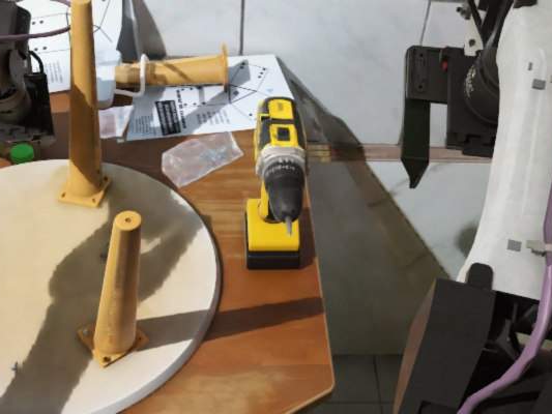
I want the depth gap: how far behind the spot at (168, 404) is the spot at (373, 110)? Roughly is fine. Roughly 0.61m
I want the depth gap: how far behind the spot at (469, 333) is the spot at (252, 245)? Roughly is fine. Roughly 0.61m
I want the depth gap: how far behind the spot at (442, 285) is the green bottle cap near (24, 156)? Roughly is fine. Roughly 0.75m
I want the depth gap: how far behind the spot at (490, 114) is the yellow leg near (84, 168)? Roughly is fine. Roughly 0.44m
What's the distance from my viewpoint to the spot at (343, 308)? Roughly is fine. Roughly 1.72m
Can you estimate how far the yellow leg near (84, 168) is from the green bottle cap near (24, 156)? Roughly is fine. Roughly 0.14m
